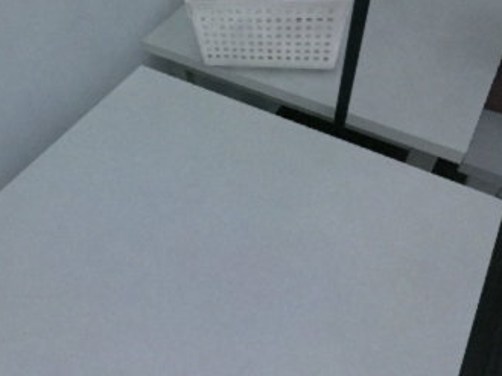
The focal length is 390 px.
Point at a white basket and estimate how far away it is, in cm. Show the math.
Pixel: (273, 40)
Endpoints: (184, 1), (349, 6)
Size in pixels = sqrt((349 - 184)^2 + (6 - 1)^2) = 165 px
Actual size ≈ 24.8 cm
Depth = focal length * actual size / size in pixels = 390 * 24.8 / 165 = 58.6 cm
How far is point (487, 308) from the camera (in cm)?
104.5
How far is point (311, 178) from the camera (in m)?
0.532
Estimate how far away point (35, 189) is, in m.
0.592
